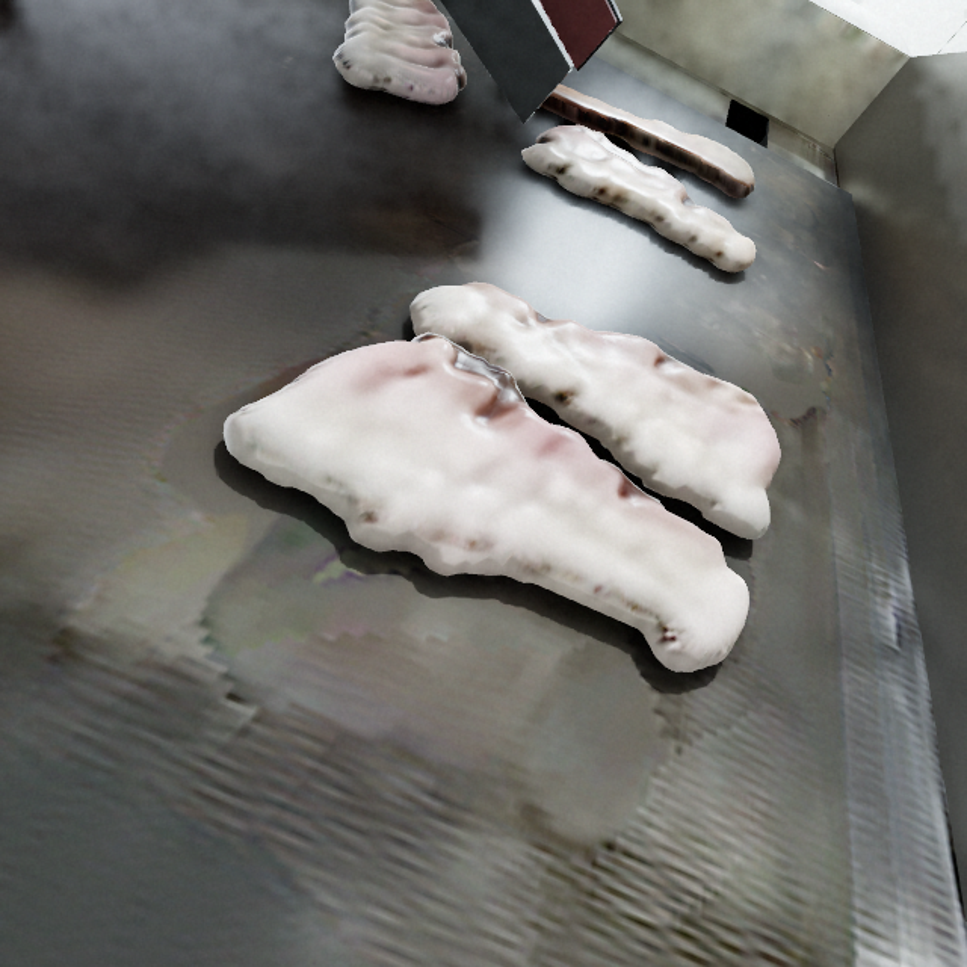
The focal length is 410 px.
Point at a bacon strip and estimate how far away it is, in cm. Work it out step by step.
Pixel: (700, 417)
Opposite edges: (423, 291), (771, 480)
Span in the image = √((771 − 423)² + (480 − 291)²) = 396 px
Actual span ≈ 12.3 cm
Distance = focal length × actual span / span in the image = 410 × 12.3 / 396 = 12.7 cm
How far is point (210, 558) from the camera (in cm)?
8.8
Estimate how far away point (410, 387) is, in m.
0.108
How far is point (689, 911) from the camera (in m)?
0.082
